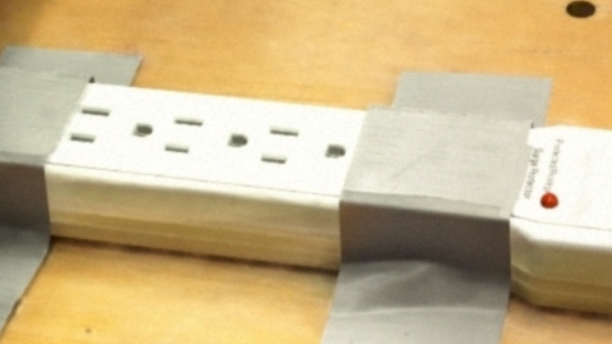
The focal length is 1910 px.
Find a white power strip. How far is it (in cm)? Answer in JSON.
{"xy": [162, 183], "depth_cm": 53.5}
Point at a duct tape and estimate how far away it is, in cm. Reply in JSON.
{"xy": [440, 267], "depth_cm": 52.6}
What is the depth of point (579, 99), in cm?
59.0
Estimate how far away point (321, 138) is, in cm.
54.2
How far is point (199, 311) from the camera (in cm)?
53.5
